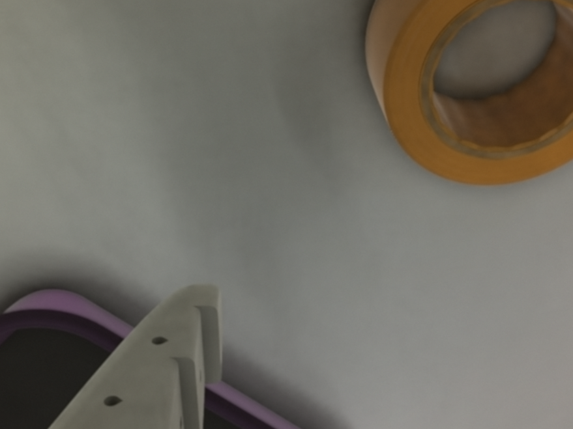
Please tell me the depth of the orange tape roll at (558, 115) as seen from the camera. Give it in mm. 131 mm
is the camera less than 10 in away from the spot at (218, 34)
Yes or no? yes
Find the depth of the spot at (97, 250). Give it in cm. 15.9 cm
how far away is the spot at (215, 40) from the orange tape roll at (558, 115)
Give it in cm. 6.0 cm
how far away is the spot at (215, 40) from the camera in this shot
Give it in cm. 13.5 cm
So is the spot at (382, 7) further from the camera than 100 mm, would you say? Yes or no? yes
